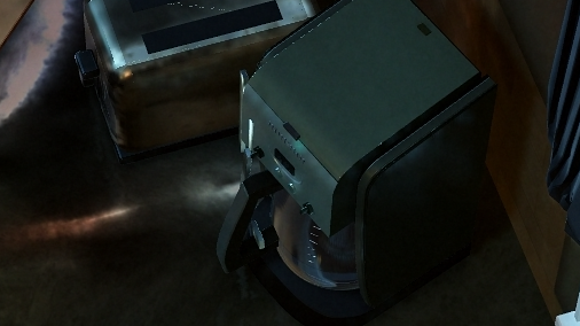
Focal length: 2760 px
How far apart, point to point, are the coffee maker located at (x=366, y=79) and pixel (x=7, y=24)? Answer in a sentence. The real-world distance between the coffee maker located at (x=366, y=79) and pixel (x=7, y=24) is approximately 62cm.
From this vantage point, how far off is the coffee maker located at (x=366, y=79)? Answer in a sentence. The depth of the coffee maker located at (x=366, y=79) is 288cm.
How far does pixel (x=7, y=24) lie from the point of view of this shot? Answer in a sentence. From the lens, pixel (x=7, y=24) is about 333cm away.
